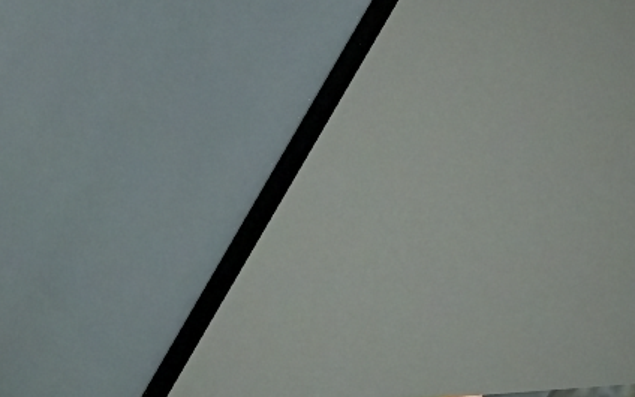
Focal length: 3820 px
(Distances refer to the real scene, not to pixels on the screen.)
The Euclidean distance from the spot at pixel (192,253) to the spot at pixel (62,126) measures 3.8 centimetres.
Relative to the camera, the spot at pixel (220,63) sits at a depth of 68.7 centimetres.
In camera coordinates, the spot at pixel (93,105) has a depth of 70.3 centimetres.
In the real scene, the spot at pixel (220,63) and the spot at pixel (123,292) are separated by 4.7 centimetres, point to point.
